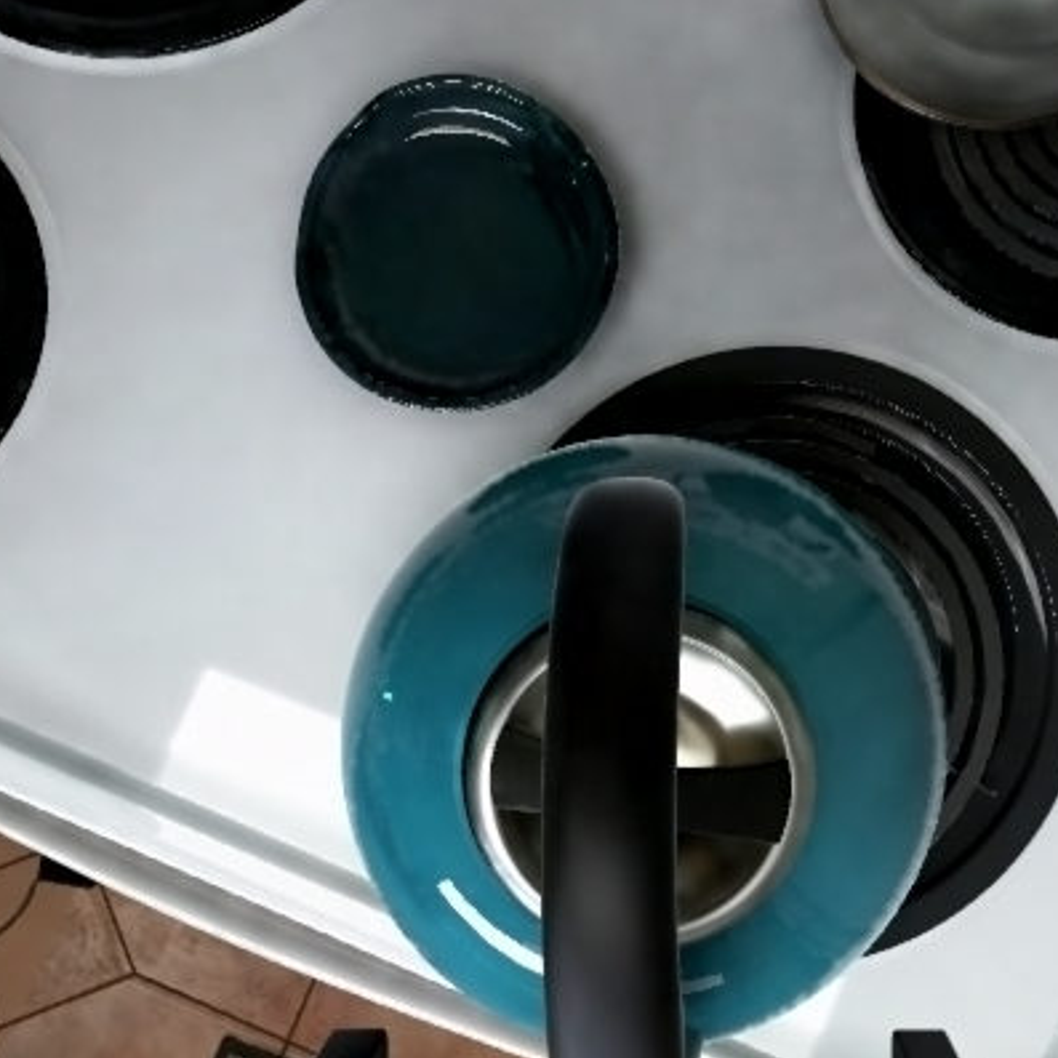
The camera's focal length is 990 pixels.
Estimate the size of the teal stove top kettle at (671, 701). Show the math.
Real size ≈ 18.1 cm
Opposite edges: (473, 999), (815, 486)
Size in the image = √((815 - 473)² + (999 - 486)²) = 617 px
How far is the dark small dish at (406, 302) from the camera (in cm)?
37.3
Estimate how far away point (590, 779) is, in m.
0.194
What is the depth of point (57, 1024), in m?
1.269
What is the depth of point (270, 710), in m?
0.394
